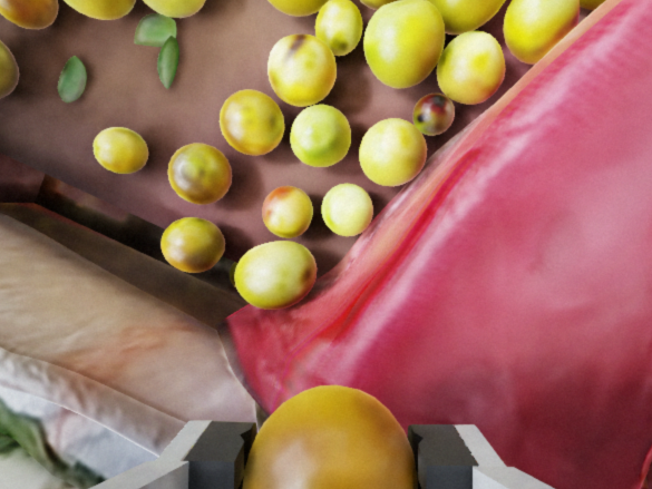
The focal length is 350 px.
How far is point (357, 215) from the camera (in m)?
0.187
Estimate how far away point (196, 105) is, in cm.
21.5
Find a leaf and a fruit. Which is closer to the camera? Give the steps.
Leaf: pixel (76, 84), depth ≈ 21.5 cm
Fruit: pixel (339, 451), depth ≈ 5.9 cm
Comparison: 5.9 < 21.5
Answer: fruit
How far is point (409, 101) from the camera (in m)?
0.208
